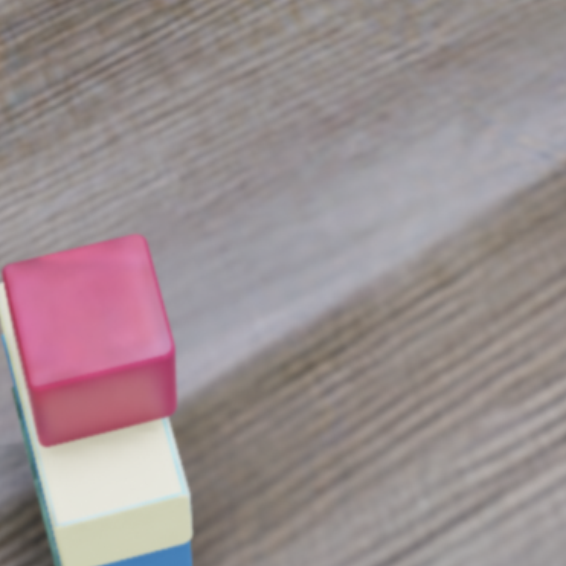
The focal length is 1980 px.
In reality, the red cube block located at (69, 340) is 0.030m wide.
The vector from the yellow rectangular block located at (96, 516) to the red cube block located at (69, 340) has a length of 0.040m.
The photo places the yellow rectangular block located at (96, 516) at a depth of 0.411m.
